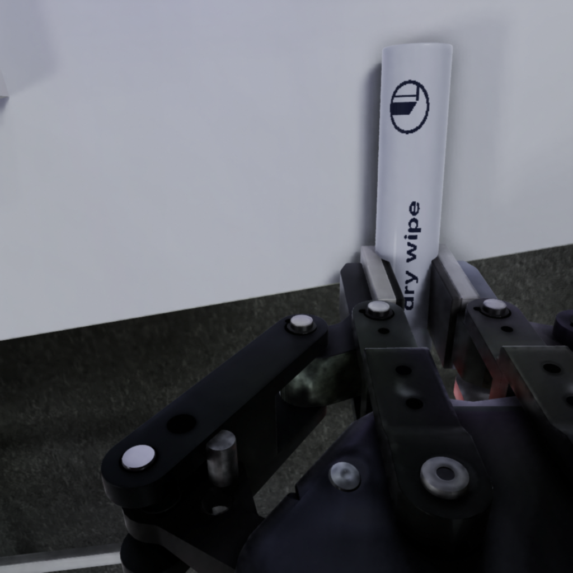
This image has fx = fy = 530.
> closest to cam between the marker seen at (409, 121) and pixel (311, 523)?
pixel (311, 523)
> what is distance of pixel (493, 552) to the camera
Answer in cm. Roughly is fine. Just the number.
7
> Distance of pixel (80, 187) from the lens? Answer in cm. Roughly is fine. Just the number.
17
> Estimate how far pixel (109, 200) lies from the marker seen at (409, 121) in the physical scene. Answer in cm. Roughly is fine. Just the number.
9
